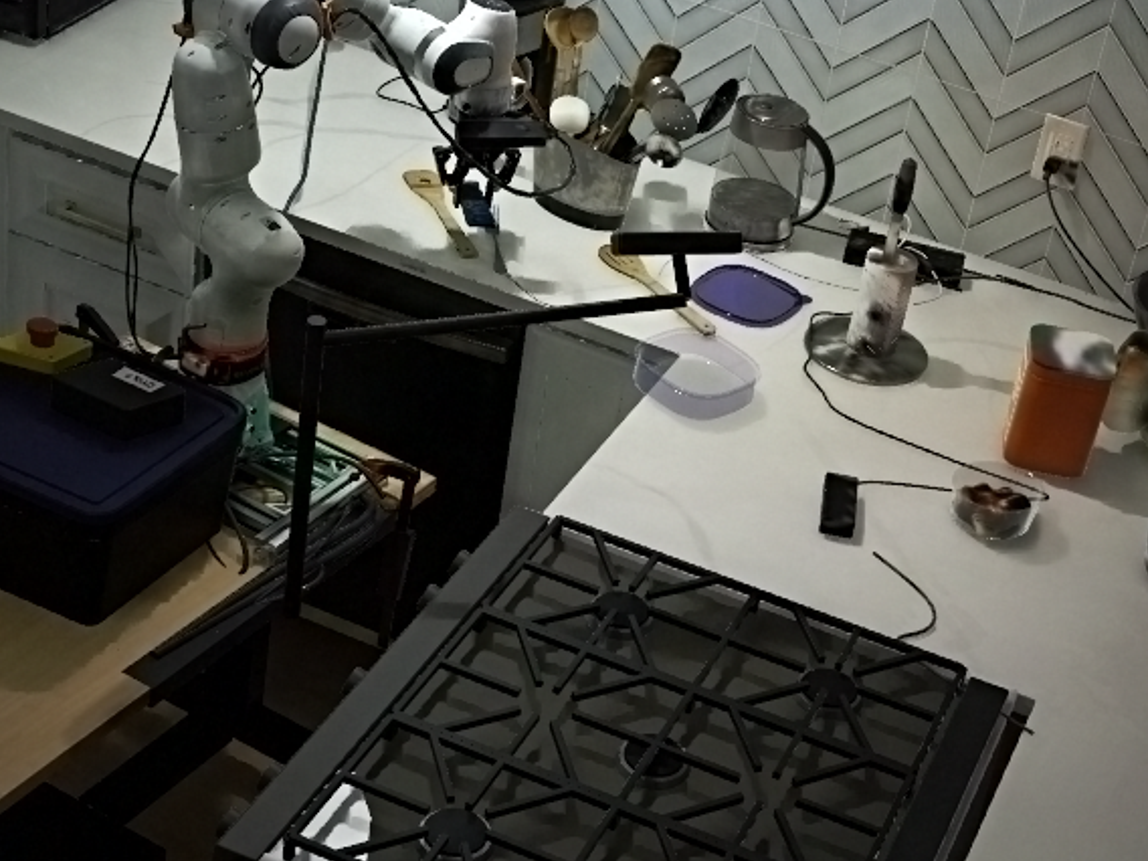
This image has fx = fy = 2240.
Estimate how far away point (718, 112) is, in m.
3.715
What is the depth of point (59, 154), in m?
3.799
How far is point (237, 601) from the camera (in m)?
3.077
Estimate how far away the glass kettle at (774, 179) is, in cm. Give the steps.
Real size ≈ 24.1 cm
Edge pixels: (757, 240), (796, 103)
Size in pixels = √((796 - 757)² + (240 - 103)²) = 142 px
Distance from the camera = focal length · real size / size in pixels = 2240 · 24.1 / 142 = 380.2 cm
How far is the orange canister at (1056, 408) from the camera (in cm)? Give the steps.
Real size ≈ 22.3 cm
Edge pixels: (1039, 472), (1079, 330)
Size in pixels = √((1079 - 1039)² + (472 - 330)²) = 148 px
Distance from the camera = focal length · real size / size in pixels = 2240 · 22.3 / 148 = 337.5 cm
